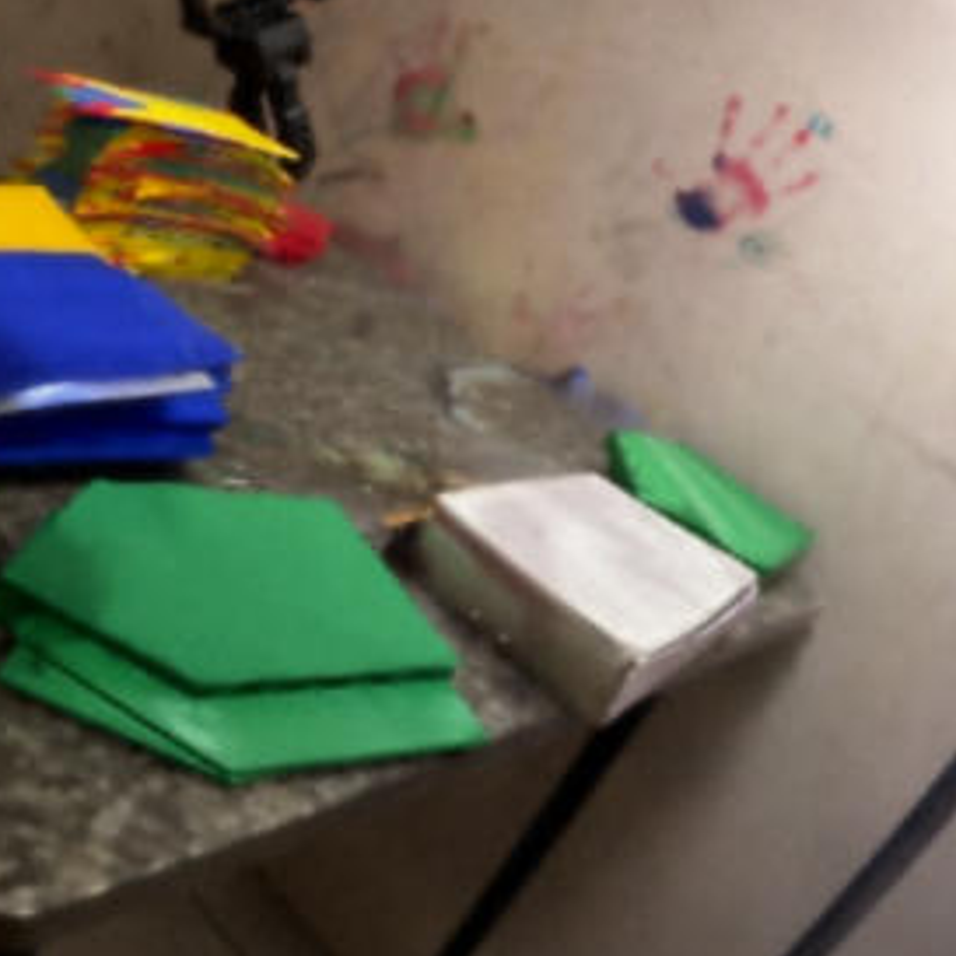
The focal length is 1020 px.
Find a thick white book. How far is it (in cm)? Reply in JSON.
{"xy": [614, 621], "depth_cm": 48.6}
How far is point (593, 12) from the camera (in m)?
0.845
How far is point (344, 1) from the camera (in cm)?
102.9
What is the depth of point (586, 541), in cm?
56.4
